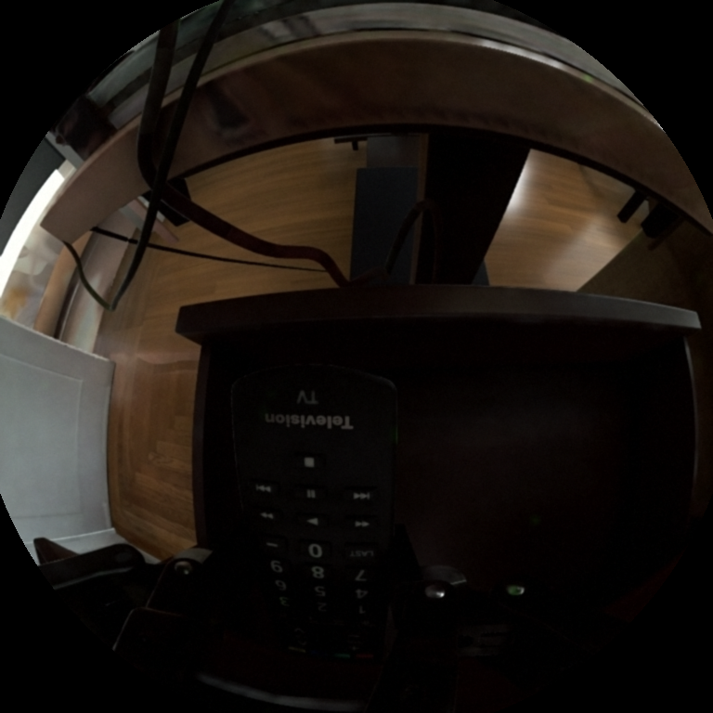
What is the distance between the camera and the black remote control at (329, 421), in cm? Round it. 7 cm from the camera.
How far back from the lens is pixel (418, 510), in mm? About 159 mm from the camera.
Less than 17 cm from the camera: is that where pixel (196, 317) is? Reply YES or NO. YES.
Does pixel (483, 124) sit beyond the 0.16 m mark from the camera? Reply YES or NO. NO.
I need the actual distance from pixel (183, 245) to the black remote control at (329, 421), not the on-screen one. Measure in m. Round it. 1.38 m
